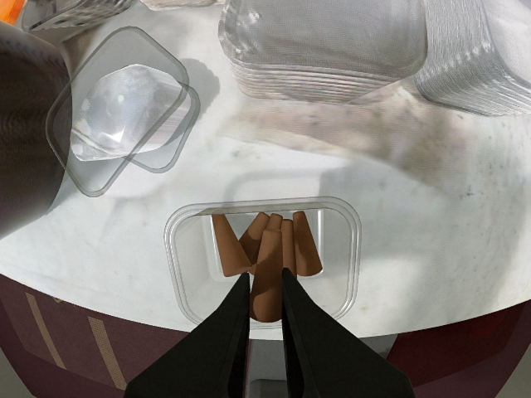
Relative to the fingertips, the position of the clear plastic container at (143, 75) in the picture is higher.
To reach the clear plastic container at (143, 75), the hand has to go left.
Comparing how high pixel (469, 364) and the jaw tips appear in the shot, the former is lower.
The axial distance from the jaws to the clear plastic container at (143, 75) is 3.8 cm.
